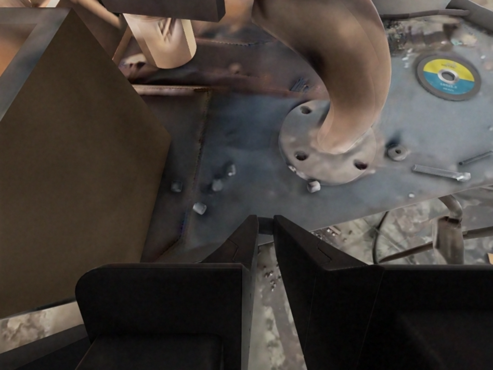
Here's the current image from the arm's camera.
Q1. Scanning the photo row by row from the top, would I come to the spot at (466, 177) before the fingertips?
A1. yes

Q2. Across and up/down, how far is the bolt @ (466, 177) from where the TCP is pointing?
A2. right: 8.0 inches; up: 0.0 inches

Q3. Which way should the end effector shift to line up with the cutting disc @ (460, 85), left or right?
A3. right

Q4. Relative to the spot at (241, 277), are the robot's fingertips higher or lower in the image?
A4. higher

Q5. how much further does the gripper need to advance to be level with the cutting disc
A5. approx. 6.6 inches

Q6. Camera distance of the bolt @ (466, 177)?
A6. approx. 7.6 inches

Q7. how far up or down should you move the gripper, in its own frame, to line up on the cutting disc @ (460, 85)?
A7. up: 3.6 inches

